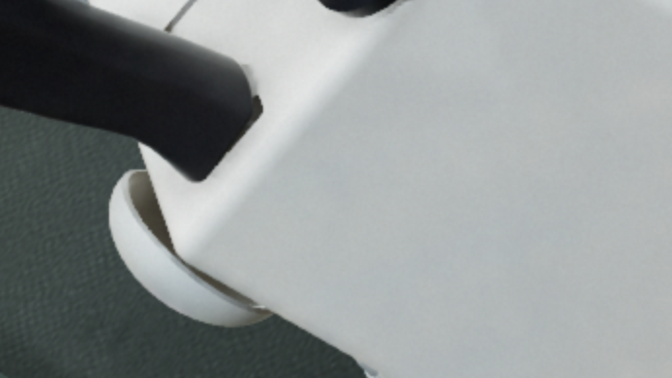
<question>does the camera sit more than 50cm from the toy knife seen at (41, 51)
Answer in JSON.</question>
<answer>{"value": false}</answer>
<question>Under 30cm from the camera, the surface at (55, 160)? Answer in JSON.</question>
<answer>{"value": false}</answer>
<question>What's the z-distance of the surface at (466, 301) from the camera in centimetres? Answer in JSON.</question>
<answer>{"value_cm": 40.6}</answer>
